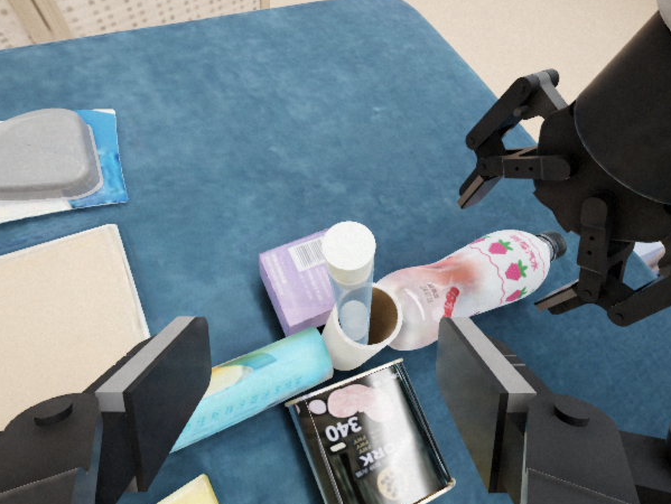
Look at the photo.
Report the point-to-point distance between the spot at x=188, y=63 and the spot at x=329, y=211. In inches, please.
10.6
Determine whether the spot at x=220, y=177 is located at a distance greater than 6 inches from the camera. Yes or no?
yes
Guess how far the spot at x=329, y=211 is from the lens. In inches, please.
15.1
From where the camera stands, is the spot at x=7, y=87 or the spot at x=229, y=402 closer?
spot at x=229, y=402
